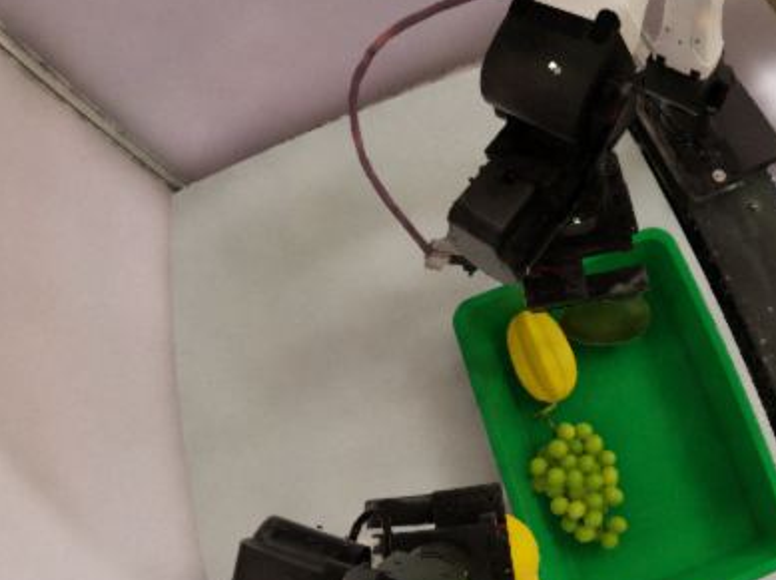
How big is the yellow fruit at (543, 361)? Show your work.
Actual span ≈ 10.2 cm
Edges: (520, 313), (562, 398)
Span in pixels = √((562 - 520)² + (398 - 313)²) = 95 px
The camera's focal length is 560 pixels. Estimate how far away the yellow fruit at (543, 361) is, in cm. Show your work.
Depth = focal length · actual span / span in pixels = 560 · 10.2 / 95 = 60.1 cm
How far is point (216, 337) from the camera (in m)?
0.74
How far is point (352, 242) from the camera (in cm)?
74.5
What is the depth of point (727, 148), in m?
0.62
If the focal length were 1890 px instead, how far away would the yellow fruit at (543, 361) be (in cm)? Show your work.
Depth = focal length · actual span / span in pixels = 1890 · 10.2 / 95 = 202.9 cm
